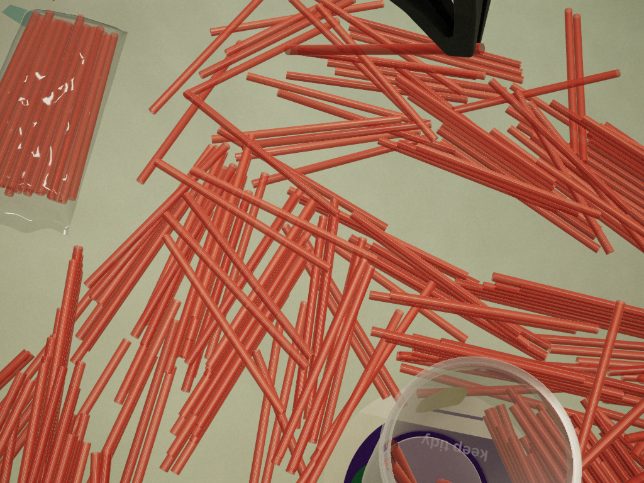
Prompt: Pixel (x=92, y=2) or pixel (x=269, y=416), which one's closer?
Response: Pixel (x=269, y=416)

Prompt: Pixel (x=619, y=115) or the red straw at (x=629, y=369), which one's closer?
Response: The red straw at (x=629, y=369)

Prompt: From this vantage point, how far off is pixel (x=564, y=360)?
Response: 0.579 m

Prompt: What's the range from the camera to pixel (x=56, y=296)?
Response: 0.562 m

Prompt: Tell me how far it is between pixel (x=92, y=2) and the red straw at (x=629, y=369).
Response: 0.428 m

